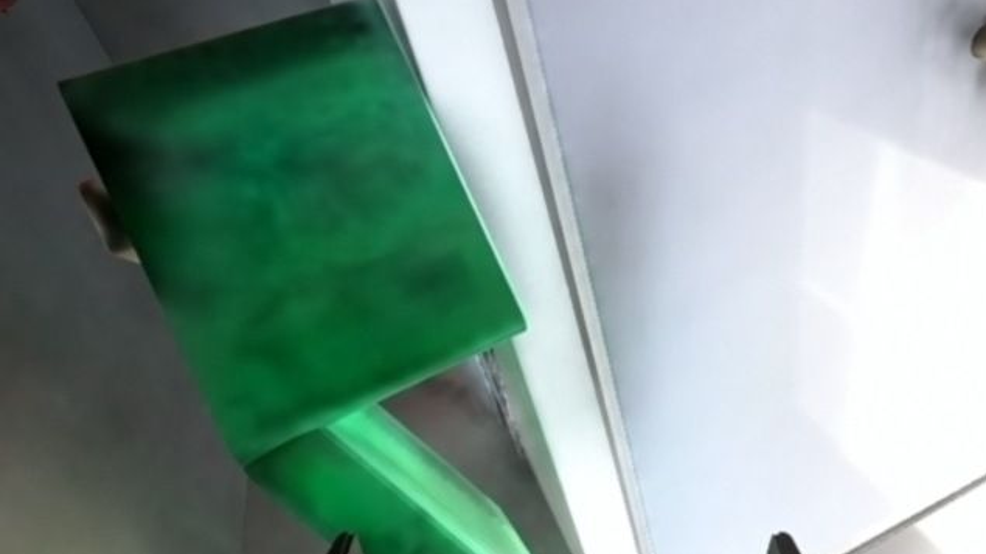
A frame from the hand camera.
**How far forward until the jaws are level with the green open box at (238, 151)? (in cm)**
4.9 cm from the fingertips.

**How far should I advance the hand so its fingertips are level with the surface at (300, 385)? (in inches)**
Something like 0.9 in.

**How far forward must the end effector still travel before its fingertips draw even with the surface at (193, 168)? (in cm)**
About 4.5 cm.

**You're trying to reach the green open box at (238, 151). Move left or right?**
For the green open box at (238, 151), it's left.

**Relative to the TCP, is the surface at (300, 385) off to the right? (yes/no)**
no

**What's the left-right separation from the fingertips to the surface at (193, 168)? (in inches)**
2.8 in to the left, more or less.

